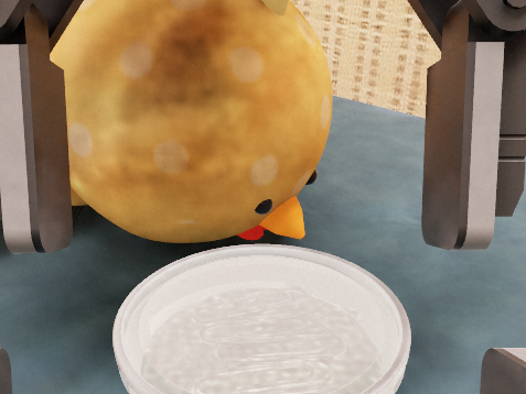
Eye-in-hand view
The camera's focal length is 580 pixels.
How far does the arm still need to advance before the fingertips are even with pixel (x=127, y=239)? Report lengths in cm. 11.6 centimeters.
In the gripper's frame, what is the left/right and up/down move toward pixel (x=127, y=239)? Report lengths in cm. Left: 4.5 centimeters / up: 2.0 centimeters.
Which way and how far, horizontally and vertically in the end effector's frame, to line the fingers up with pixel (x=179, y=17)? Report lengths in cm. Left: 1.8 centimeters / up: 8.5 centimeters.
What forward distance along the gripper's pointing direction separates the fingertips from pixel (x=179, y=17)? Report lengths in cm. 5.6 centimeters.
